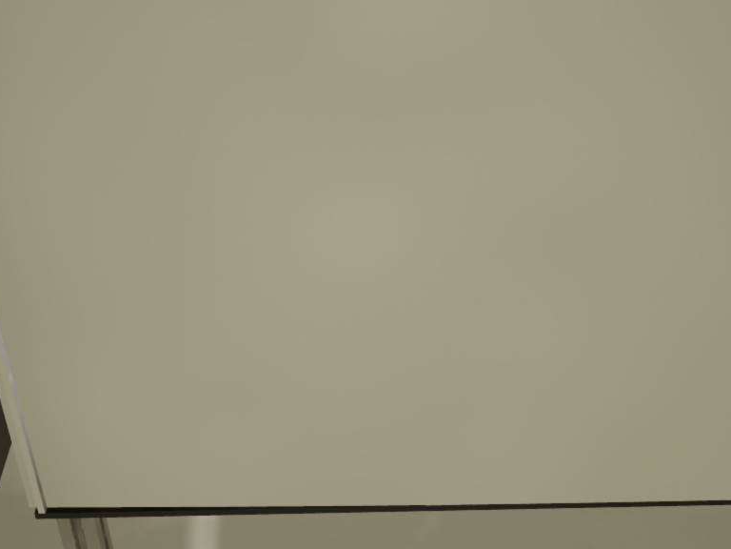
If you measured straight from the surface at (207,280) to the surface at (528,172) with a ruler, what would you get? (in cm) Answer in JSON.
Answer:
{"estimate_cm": 22.3}
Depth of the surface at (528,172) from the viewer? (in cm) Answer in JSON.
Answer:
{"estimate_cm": 85.3}
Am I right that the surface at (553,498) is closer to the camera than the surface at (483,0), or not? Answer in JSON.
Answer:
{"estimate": false}
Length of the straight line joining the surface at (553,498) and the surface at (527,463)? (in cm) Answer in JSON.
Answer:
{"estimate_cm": 4.1}
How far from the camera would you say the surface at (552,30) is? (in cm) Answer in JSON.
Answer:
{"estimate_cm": 79.4}
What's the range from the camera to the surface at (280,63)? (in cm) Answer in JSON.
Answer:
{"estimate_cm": 81.1}
